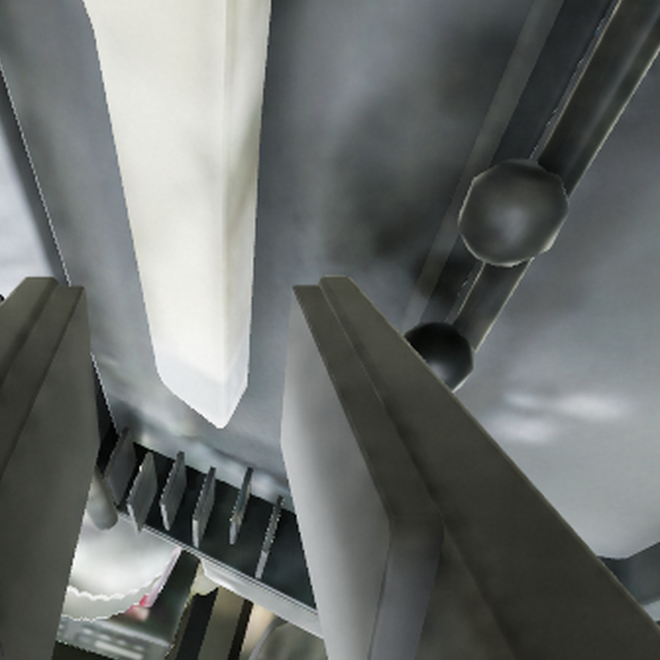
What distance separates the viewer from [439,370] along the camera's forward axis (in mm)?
80

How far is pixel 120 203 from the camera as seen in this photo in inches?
4.03

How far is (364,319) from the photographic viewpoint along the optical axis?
0.202 feet

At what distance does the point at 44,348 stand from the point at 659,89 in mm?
64

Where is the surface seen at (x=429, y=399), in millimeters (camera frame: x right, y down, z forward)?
(7, 5, 48)

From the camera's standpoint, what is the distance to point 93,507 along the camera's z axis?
0.157 m

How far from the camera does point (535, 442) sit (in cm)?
12.5

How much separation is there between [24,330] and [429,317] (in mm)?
64

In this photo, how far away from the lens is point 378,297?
100 millimetres

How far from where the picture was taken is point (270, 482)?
0.564 feet

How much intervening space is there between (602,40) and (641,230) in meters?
0.034

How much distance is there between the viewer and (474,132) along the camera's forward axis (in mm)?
75

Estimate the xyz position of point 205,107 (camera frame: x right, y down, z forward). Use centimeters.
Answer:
(-1.4, -2.4, 6.8)

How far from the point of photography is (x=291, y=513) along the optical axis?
183 mm

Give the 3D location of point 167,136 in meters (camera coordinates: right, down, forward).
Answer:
(-0.020, -0.023, 0.073)
